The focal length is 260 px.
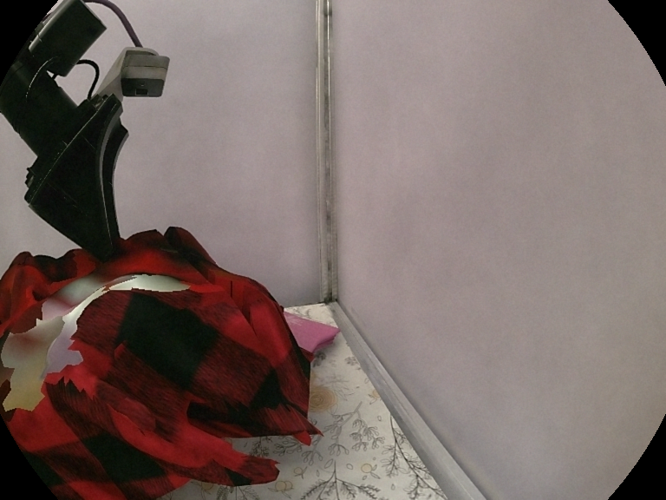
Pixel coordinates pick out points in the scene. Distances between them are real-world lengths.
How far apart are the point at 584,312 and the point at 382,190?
0.775ft

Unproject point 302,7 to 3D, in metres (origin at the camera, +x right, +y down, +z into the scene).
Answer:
(-0.065, -0.515, 0.367)

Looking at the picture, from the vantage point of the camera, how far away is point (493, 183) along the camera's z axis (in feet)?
0.437

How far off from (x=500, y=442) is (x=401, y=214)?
22.2 cm

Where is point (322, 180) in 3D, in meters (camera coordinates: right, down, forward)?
(-0.019, -0.125, 0.446)

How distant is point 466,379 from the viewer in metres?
0.164

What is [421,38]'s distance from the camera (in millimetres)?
163

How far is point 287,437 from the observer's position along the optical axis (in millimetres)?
186

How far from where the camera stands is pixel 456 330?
0.178 m

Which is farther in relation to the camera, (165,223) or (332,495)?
(165,223)

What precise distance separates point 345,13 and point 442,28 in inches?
11.37

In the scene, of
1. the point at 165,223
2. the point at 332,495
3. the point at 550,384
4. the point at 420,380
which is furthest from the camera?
the point at 165,223

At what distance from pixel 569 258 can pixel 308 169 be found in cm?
43.8

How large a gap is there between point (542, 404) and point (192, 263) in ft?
0.869

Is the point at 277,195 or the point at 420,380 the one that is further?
the point at 277,195

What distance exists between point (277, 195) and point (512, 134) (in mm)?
407

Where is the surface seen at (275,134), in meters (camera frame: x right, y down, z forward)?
(-0.106, -0.214, 0.431)

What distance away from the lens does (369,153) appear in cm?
30.4

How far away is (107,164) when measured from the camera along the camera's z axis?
0.170 meters

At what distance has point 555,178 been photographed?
91mm

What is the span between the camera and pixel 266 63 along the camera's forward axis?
38.9 cm

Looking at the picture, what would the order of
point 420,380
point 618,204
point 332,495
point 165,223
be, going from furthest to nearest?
point 165,223
point 420,380
point 332,495
point 618,204

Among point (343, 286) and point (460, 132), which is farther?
point (343, 286)
